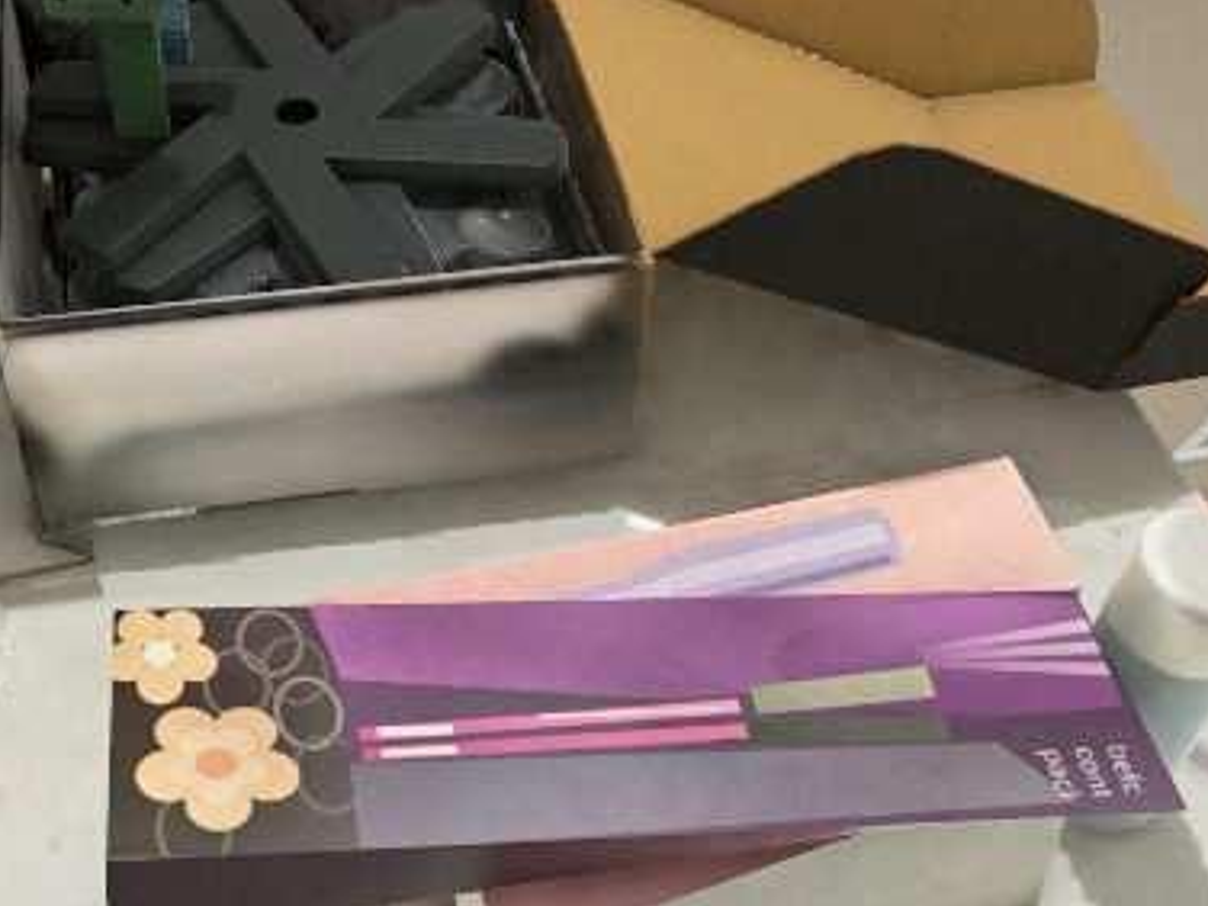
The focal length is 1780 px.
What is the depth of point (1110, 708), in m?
0.617
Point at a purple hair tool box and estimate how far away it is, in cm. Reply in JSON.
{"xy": [1026, 695], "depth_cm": 61.6}
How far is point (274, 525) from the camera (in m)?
0.806
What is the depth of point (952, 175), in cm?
73.3
